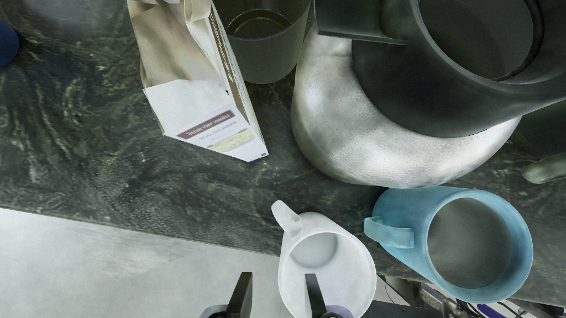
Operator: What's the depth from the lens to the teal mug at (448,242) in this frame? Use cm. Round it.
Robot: 20
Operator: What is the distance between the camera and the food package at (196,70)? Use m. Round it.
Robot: 0.14
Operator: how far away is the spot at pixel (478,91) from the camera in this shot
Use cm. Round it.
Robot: 7
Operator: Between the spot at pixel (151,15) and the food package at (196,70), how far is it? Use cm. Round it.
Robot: 5
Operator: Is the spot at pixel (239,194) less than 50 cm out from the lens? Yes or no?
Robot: yes
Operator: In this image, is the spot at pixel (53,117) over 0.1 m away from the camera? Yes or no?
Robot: yes
